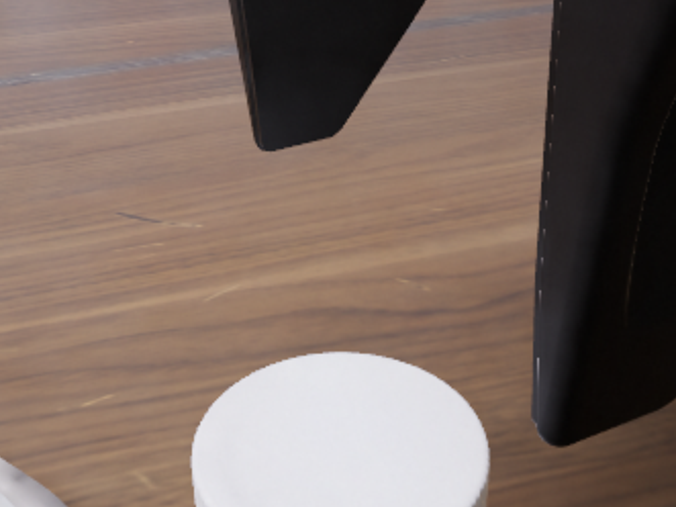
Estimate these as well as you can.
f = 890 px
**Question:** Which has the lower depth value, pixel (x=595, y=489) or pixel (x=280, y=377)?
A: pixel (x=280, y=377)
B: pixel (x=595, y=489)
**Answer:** A

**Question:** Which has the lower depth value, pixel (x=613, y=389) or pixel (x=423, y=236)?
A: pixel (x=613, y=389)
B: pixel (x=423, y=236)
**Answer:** A

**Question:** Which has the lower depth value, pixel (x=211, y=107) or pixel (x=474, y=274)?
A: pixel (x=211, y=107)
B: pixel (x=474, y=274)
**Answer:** B

